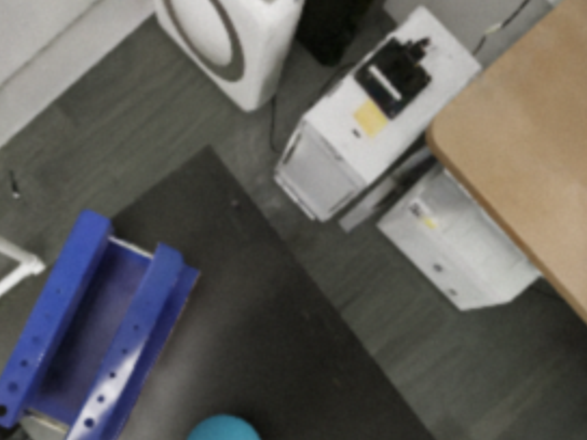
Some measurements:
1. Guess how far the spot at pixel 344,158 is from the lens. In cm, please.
117.0 cm
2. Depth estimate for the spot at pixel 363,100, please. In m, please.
1.214 m
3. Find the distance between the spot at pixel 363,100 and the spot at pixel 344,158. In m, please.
0.142 m
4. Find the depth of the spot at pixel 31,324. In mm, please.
317 mm
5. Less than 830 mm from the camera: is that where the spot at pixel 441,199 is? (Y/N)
N
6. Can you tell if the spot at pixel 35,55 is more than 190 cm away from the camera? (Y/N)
N
